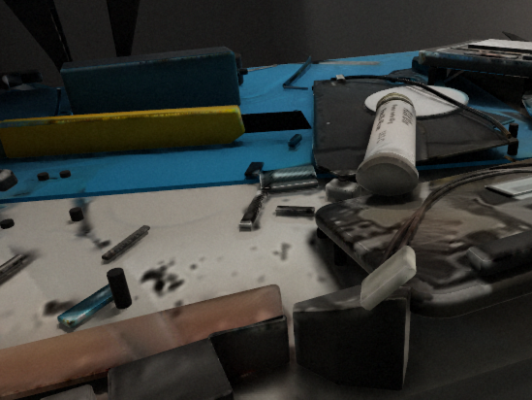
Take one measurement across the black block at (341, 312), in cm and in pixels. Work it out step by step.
True size: about 2.6 cm
Edge pixels: (292, 308), (409, 319)
Size in the image = sqrt((409 - 292)^2 + (319 - 308)^2) = 118 px
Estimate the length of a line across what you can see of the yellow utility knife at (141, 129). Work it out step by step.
True size: about 1.9 cm
Edge pixels: (141, 110), (143, 149)
Size in the image = sqrt((143 - 141)^2 + (149 - 110)^2) = 39 px
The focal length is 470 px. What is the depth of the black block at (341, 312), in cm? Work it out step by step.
Distance = focal length * true size / size in the image = 470 * 2.6 / 118 = 10.4 cm
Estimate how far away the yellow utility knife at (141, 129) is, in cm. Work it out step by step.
Distance = focal length * true size / size in the image = 470 * 1.9 / 39 = 22.9 cm
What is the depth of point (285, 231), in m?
0.166
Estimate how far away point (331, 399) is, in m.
0.103
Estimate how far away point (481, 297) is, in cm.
9.9
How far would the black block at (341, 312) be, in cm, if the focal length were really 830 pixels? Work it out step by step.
Distance = focal length * true size / size in the image = 830 * 2.6 / 118 = 18.3 cm
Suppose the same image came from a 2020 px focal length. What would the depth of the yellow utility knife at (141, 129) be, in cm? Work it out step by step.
Distance = focal length * true size / size in the image = 2020 * 1.9 / 39 = 98.4 cm
